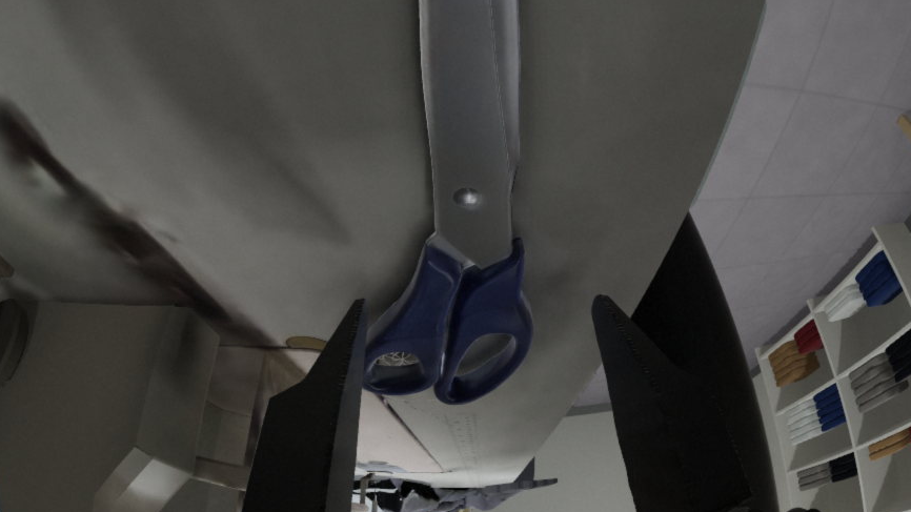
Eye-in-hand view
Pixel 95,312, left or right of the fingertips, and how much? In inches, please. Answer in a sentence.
I need to move sideways to line up with pixel 95,312, and the move is 6 in left.
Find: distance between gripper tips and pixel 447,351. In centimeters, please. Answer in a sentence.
Pixel 447,351 sits 4 cm from the gripper's fingertips.
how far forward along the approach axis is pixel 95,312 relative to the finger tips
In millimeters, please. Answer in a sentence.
Only counting the approach direction, pixel 95,312 is forward of the fingertip plane by 20 mm.
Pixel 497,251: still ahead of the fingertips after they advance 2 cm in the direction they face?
no
